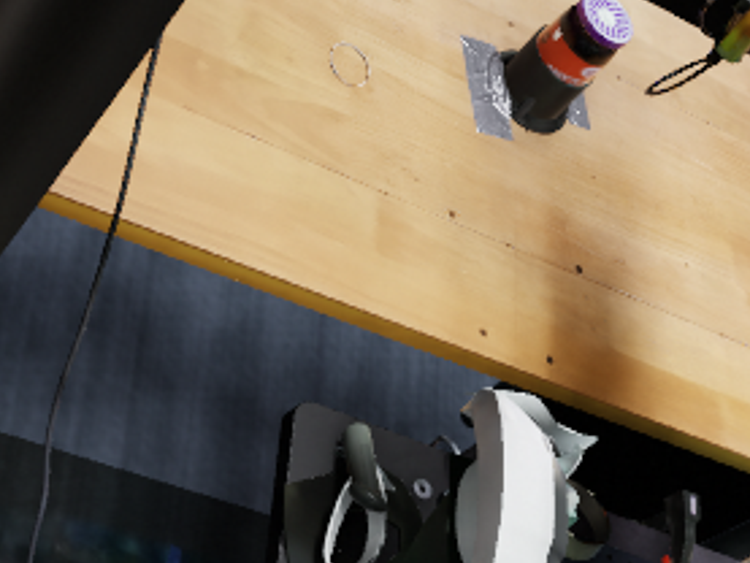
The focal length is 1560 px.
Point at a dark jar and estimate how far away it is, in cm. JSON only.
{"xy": [561, 47], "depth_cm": 160.6}
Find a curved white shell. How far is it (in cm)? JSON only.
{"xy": [537, 515], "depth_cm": 117.2}
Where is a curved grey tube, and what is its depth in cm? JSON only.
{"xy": [356, 456], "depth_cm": 135.3}
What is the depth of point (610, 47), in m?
1.591
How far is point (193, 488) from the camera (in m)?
2.312
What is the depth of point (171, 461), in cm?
231.0
